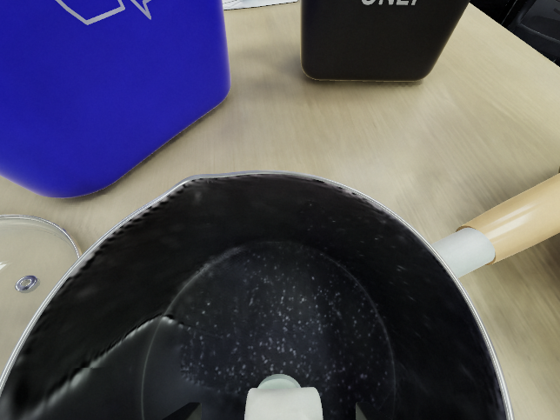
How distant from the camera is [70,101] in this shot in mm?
164

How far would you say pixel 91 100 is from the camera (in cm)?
17.3

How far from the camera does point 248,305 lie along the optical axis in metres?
0.155

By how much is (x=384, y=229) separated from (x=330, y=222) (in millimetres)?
35

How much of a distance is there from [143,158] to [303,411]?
239 mm

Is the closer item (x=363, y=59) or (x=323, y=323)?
(x=323, y=323)

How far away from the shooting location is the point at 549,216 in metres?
0.098

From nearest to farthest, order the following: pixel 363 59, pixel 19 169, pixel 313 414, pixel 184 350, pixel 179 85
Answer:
1. pixel 313 414
2. pixel 184 350
3. pixel 19 169
4. pixel 179 85
5. pixel 363 59

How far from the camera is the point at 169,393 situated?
0.422 feet

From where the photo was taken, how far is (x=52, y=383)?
0.087m

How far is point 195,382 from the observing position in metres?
0.131

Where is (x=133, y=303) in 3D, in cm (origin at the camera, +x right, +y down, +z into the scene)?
(-8.1, 5.3, 12.8)

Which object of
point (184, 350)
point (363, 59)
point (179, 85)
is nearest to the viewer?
point (184, 350)

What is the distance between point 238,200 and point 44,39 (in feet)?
0.457

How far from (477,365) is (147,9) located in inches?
10.74

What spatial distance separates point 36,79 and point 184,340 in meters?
0.178

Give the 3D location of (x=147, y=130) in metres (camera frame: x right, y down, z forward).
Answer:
(-0.118, -0.069, 0.219)

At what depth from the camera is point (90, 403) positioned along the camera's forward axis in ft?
0.327

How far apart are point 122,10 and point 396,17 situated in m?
0.245

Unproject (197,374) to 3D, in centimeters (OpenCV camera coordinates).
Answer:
(-4.9, 9.9, 13.3)

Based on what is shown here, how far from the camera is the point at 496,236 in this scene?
9.8 centimetres

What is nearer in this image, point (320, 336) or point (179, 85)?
point (320, 336)
